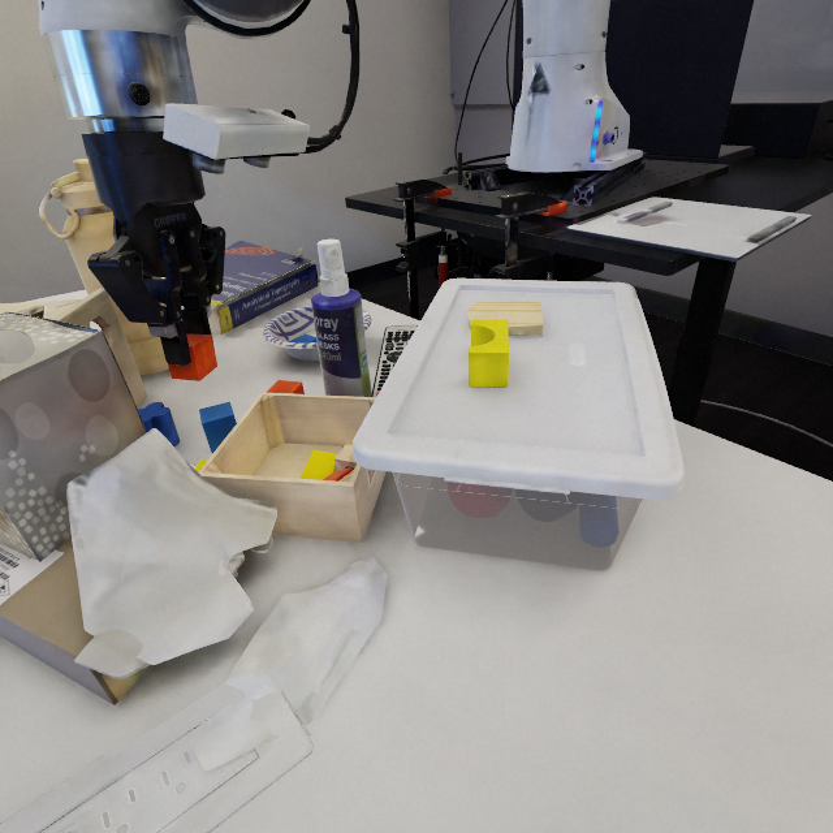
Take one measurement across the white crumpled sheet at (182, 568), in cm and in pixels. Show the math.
True size ≈ 13.8 cm
Edge pixels: (66, 496), (252, 612)
Apparent size = √((252 - 66)² + (612 - 496)²) = 219 px
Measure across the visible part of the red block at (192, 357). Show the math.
True size ≈ 4.0 cm
Edge pixels: (191, 379), (194, 334)
Apparent size = √((194 - 191)² + (379 - 334)²) = 45 px
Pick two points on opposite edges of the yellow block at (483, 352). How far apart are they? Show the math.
True size ≈ 2.9 cm
Edge pixels: (468, 352), (508, 352)
Apparent size = 508 - 468 = 40 px
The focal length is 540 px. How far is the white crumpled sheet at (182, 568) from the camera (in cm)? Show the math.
Depth = focal length · true size / apparent size = 540 · 13.8 / 219 = 34.0 cm
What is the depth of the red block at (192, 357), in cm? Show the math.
Depth = focal length · true size / apparent size = 540 · 4.0 / 45 = 48.0 cm
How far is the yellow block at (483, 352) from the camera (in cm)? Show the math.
Depth = focal length · true size / apparent size = 540 · 2.9 / 40 = 39.1 cm
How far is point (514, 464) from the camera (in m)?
0.317
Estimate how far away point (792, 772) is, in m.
0.283
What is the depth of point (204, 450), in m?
0.567
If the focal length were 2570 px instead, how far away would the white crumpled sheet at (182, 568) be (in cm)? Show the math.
Depth = focal length · true size / apparent size = 2570 · 13.8 / 219 = 161.9 cm
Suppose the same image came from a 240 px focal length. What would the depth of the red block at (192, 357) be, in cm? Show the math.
Depth = focal length · true size / apparent size = 240 · 4.0 / 45 = 21.3 cm
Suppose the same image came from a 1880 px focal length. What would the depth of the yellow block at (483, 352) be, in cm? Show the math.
Depth = focal length · true size / apparent size = 1880 · 2.9 / 40 = 136.3 cm
